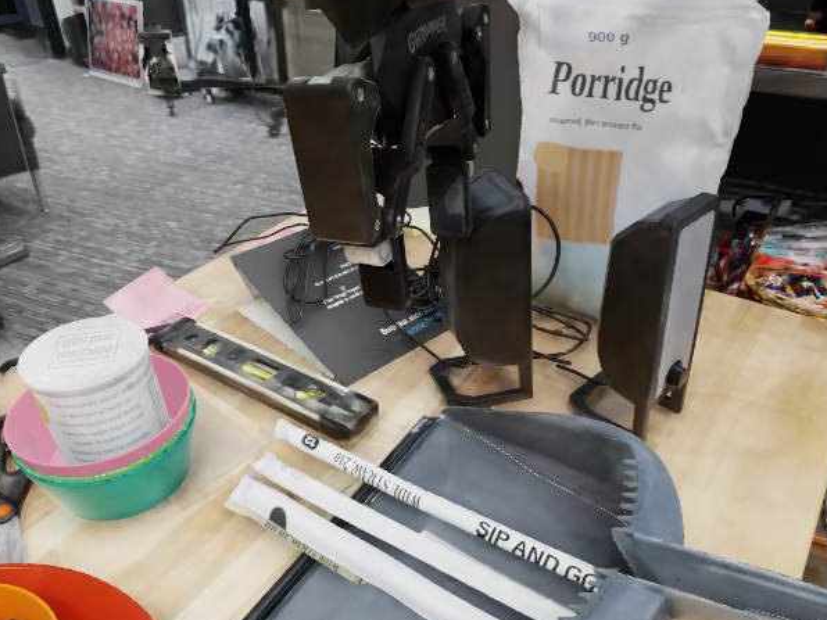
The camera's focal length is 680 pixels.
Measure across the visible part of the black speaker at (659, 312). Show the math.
Physical size ≈ 7.3 cm
Edges: (602, 297), (699, 323)
Size in pixels = √((699 − 602)² + (323 − 297)²) = 100 px
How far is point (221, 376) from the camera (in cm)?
55.6
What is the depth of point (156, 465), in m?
0.428
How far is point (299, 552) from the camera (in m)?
0.429
